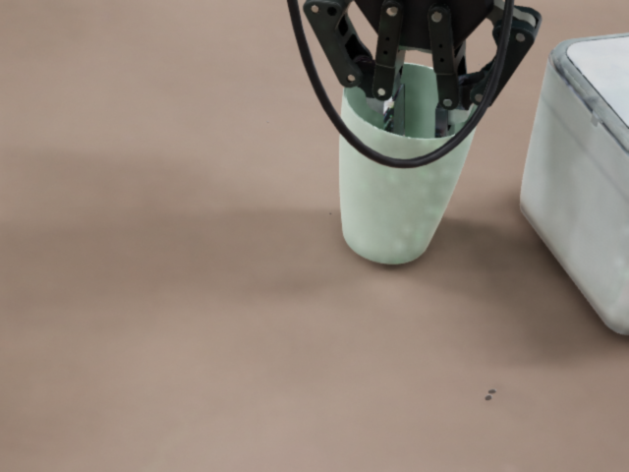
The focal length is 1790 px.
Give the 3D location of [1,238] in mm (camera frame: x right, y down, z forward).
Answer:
(-187, 1, 1064)

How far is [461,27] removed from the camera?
3.274 feet

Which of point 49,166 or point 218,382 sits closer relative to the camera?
point 218,382

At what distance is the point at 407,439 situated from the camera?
0.974 m

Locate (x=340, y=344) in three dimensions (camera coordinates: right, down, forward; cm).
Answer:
(1.5, 6.3, 102.8)

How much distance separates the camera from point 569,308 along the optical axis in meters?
1.082

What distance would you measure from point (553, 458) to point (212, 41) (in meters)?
0.439

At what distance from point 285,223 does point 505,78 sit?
18.3 cm

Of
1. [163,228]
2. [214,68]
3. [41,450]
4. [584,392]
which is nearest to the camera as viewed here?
[41,450]

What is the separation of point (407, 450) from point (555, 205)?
212 mm

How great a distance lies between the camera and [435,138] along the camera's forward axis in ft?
3.430

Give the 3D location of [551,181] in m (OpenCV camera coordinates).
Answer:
(0.146, -0.034, 1.097)

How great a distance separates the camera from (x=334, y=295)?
1062 mm

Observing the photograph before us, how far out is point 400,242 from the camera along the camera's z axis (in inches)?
42.32

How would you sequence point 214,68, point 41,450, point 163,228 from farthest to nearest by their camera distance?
1. point 214,68
2. point 163,228
3. point 41,450

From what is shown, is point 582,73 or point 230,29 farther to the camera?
point 230,29

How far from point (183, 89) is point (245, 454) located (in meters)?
0.346

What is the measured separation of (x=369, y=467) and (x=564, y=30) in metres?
0.504

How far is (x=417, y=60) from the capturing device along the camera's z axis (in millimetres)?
1282

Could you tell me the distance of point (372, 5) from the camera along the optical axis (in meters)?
1.007

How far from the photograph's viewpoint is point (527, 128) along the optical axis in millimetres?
1231

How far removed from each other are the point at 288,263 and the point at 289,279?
16 millimetres

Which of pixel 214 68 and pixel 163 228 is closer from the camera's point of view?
pixel 163 228
